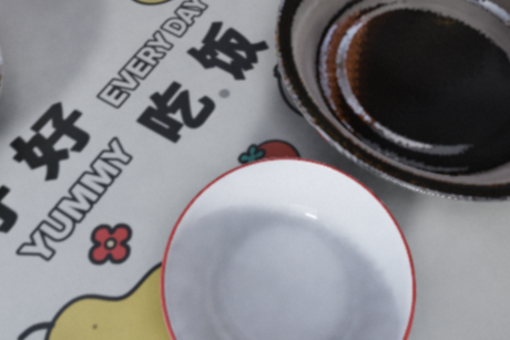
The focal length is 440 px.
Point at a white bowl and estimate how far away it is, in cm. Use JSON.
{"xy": [299, 258], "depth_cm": 17.8}
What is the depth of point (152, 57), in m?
0.23
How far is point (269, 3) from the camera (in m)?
0.25
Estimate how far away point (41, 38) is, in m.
0.23
